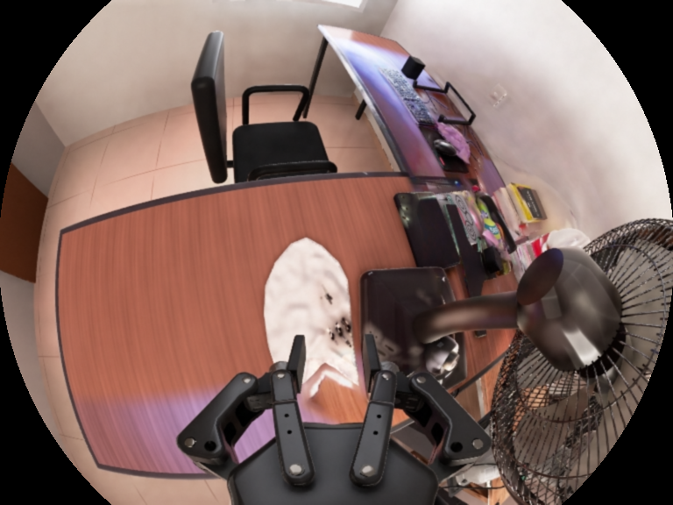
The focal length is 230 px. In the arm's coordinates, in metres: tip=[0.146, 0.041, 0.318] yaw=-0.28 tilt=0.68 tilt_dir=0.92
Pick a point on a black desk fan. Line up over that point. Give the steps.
Black desk fan: pixel (426, 318)
Going straight down, the gripper lands at: (291, 333)
Gap right in the image ≈ 0.249 m
Gap up in the image ≈ 0.026 m
Image right, in the arm's axes = (cos(yaw), sin(yaw)) = (cos(-0.28), sin(-0.28)) = (0.961, -0.276)
Image up, in the arm's axes = (-sin(yaw), cos(yaw)) = (0.276, 0.961)
Move = gap right × image right + gap up × image up = 0.249 × (0.961, -0.276) + 0.026 × (0.276, 0.961) = (0.246, -0.044) m
Target = tip + move = (0.146, 0.041) + (0.246, -0.044) = (0.392, -0.003) m
Length of the move = √(0.246² + (-0.044)²) = 0.250 m
Already lined up (within 0.02 m)? 0.250 ≥ 0.02, so no
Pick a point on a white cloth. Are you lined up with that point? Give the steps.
White cloth: pixel (298, 278)
Going straight down, the gripper lands at: (291, 333)
Gap right in the image ≈ 0.012 m
Gap up in the image ≈ 0.122 m
Image right, in the arm's axes = (cos(yaw), sin(yaw)) = (cos(-0.28), sin(-0.28)) = (0.961, -0.276)
Image up, in the arm's axes = (-sin(yaw), cos(yaw)) = (0.276, 0.961)
Move = gap right × image right + gap up × image up = 0.012 × (0.961, -0.276) + 0.122 × (0.276, 0.961) = (0.045, 0.114) m
Target = tip + move = (0.146, 0.041) + (0.045, 0.114) = (0.191, 0.155) m
Length of the move = √(0.045² + 0.114²) = 0.123 m
Lined up (within 0.02 m)? 0.123 ≥ 0.02, so no
